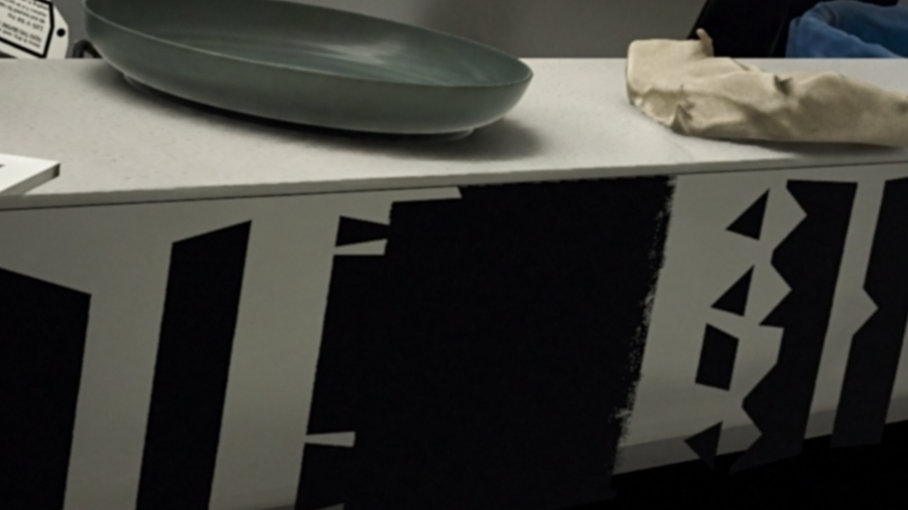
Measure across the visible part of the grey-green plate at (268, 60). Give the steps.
True size: about 23.1 cm
Opposite edges: (87, 31), (517, 103)
Apparent size = sqrt((517 - 87)^2 + (103 - 31)^2) = 436 px
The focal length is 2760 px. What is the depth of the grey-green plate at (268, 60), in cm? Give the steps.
Depth = focal length * true size / apparent size = 2760 * 23.1 / 436 = 146.2 cm
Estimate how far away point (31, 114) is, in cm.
135.5
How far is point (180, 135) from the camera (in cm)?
136.7
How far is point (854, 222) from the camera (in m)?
1.017
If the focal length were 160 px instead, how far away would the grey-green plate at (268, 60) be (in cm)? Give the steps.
Depth = focal length * true size / apparent size = 160 * 23.1 / 436 = 8.5 cm
